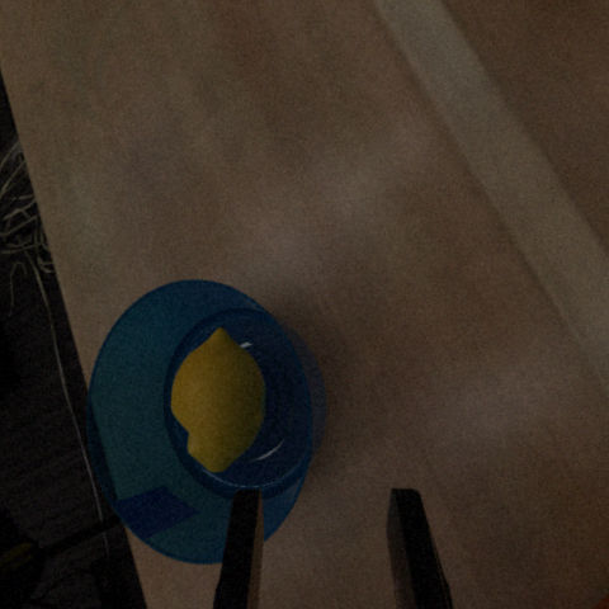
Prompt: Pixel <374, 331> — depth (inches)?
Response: 8.5

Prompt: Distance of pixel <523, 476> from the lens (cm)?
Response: 18.7

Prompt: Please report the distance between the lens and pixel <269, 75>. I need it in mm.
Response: 247

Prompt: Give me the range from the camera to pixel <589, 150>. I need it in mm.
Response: 183

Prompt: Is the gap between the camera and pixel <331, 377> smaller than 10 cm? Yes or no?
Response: no

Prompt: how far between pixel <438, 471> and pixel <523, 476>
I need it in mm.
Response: 34

